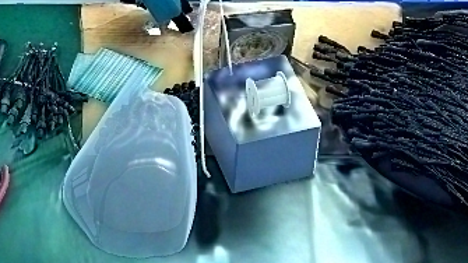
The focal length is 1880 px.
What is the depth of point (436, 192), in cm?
296.7
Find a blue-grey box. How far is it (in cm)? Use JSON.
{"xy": [252, 121], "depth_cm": 292.9}
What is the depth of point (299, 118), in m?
2.931
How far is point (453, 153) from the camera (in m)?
2.980
